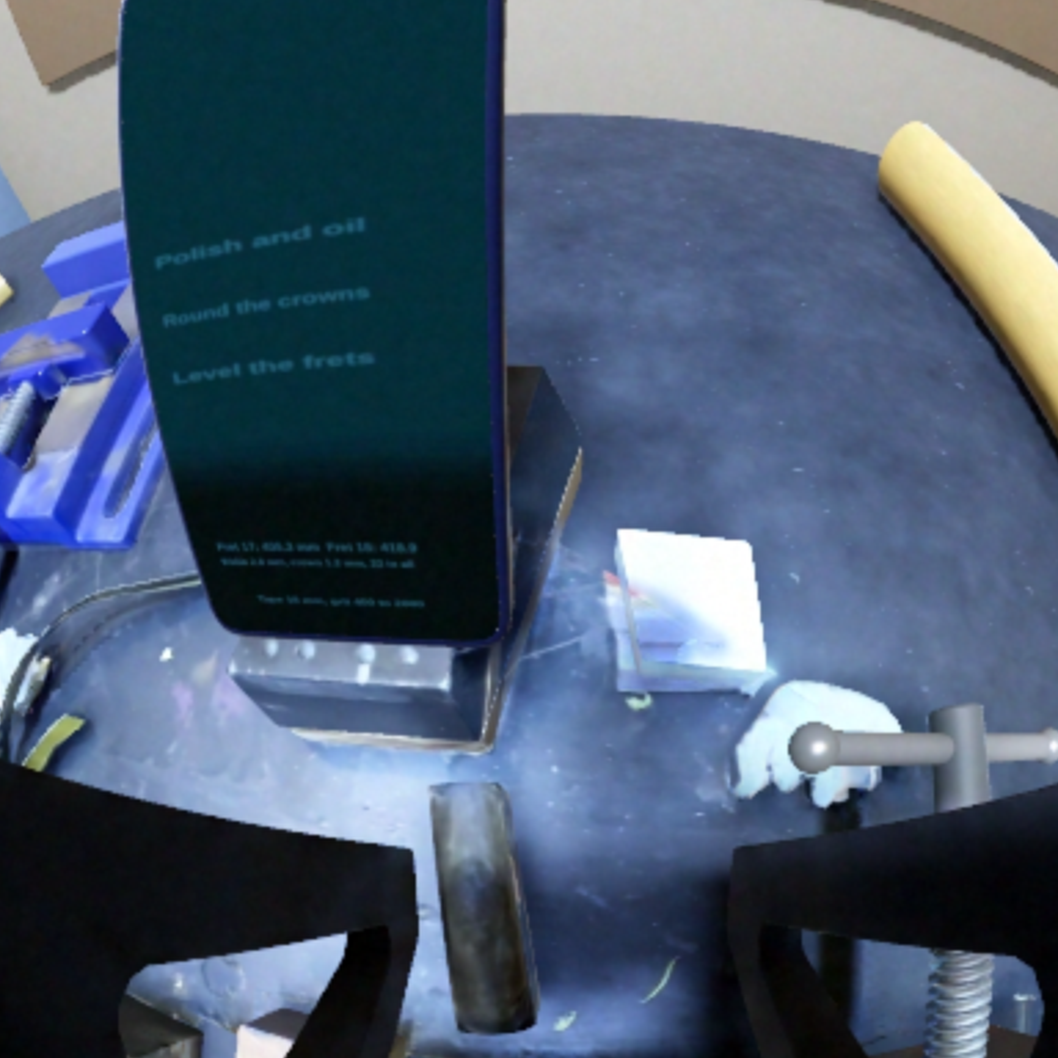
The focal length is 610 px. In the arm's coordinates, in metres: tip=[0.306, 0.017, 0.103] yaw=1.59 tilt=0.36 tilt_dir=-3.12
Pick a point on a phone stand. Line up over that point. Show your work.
Phone stand: at (422, 684)
Spot straight below the gripper: (569, 875)
Error right in the picture ≈ -0.032 m
Error up in the picture ≈ 0.043 m
Picture right, in the arm's axes = (cos(yaw), sin(yaw)) = (cos(1.59), sin(1.59)) = (-0.019, 1.000)
Picture up, in the arm's axes = (-sin(yaw), cos(yaw)) = (-1.000, -0.019)
Move = error right * picture right + error up * picture up = -0.032 * (-0.019, 1.000) + 0.043 * (-1.000, -0.019) = (-0.042, -0.033) m
Target = tip + move = (0.306, 0.017) + (-0.042, -0.033) = (0.264, -0.016) m
Length of the move = sqrt((-0.042)^2 + (-0.033)^2) = 0.053 m
Lined up already (within 0.02 m)? 0.053 >= 0.02, so no
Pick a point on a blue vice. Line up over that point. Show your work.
Blue vice: at (31, 472)
Spot straight below the gripper: (569, 875)
Error right in the picture ≈ -0.235 m
Error up in the picture ≈ 0.137 m
Picture right, in the arm's axes = (cos(yaw), sin(yaw)) = (cos(1.59), sin(1.59)) = (-0.019, 1.000)
Picture up, in the arm's axes = (-sin(yaw), cos(yaw)) = (-1.000, -0.019)
Move = error right * picture right + error up * picture up = -0.235 * (-0.019, 1.000) + 0.137 * (-1.000, -0.019) = (-0.133, -0.238) m
Target = tip + move = (0.306, 0.017) + (-0.133, -0.238) = (0.173, -0.221) m
Length of the move = sqrt((-0.133)^2 + (-0.238)^2) = 0.273 m
Lined up already (within 0.02 m)? 0.273 >= 0.02, so no
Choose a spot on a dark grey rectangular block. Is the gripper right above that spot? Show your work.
Dark grey rectangular block: at (480, 973)
Spot straight below the gripper: (569, 875)
Error right in the picture ≈ -0.020 m
Error up in the picture ≈ -0.023 m
Picture right, in the arm's axes = (cos(yaw), sin(yaw)) = (cos(1.59), sin(1.59)) = (-0.019, 1.000)
Picture up, in the arm's axes = (-sin(yaw), cos(yaw)) = (-1.000, -0.019)
Move = error right * picture right + error up * picture up = -0.020 * (-0.019, 1.000) + (-0.023) * (-1.000, -0.019) = (0.023, -0.020) m
Target = tip + move = (0.306, 0.017) + (0.023, -0.020) = (0.329, -0.003) m
Length of the move = sqrt(0.023^2 + (-0.020)^2) = 0.030 m
Lined up (within 0.02 m)? 0.030 >= 0.02, so no
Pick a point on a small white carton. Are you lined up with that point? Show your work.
Small white carton: at (676, 640)
Spot straight below the gripper: (569, 875)
Error right in the picture ≈ 0.031 m
Error up in the picture ≈ 0.066 m
Picture right, in the arm's axes = (cos(yaw), sin(yaw)) = (cos(1.59), sin(1.59)) = (-0.019, 1.000)
Picture up, in the arm's axes = (-sin(yaw), cos(yaw)) = (-1.000, -0.019)
Move = error right * picture right + error up * picture up = 0.031 * (-0.019, 1.000) + 0.066 * (-1.000, -0.019) = (-0.067, 0.030) m
Target = tip + move = (0.306, 0.017) + (-0.067, 0.030) = (0.239, 0.047) m
Length of the move = sqrt((-0.067)^2 + 0.030^2) = 0.073 m
Lined up (within 0.02 m)? 0.073 >= 0.02, so no
